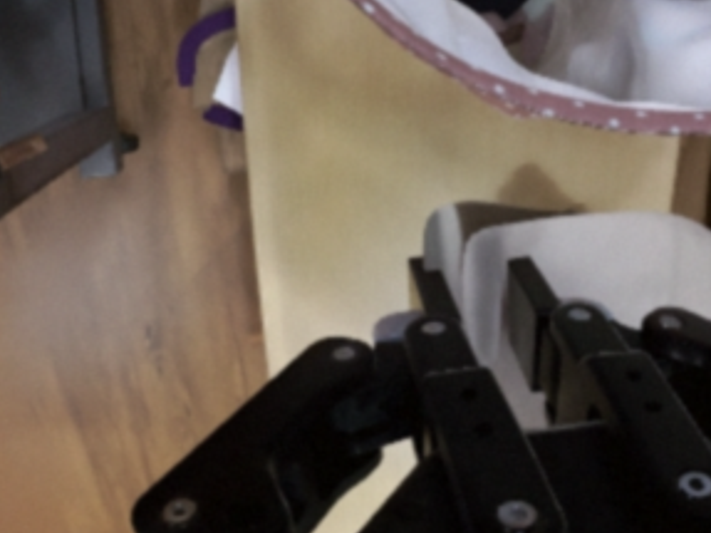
Input: What's the depth of the point at (637,360) in this frame? I need it in centimeters. A rough figure will do. Return JSON.
Output: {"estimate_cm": 10}
Input: From the camera, how far is the point at (474,360)? I need it in centimeters. A rough figure will do. Return JSON.
Output: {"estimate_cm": 12}
Input: I'd like the distance from the camera to the point at (543,234). I need it in centimeters. A rough figure will do. Return JSON.
Output: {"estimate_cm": 17}
Input: Tell me how far into the scene the point at (608,68) sits, measured from the camera. I need it in centimeters. A rough figure will do. Return JSON.
Output: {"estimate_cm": 38}
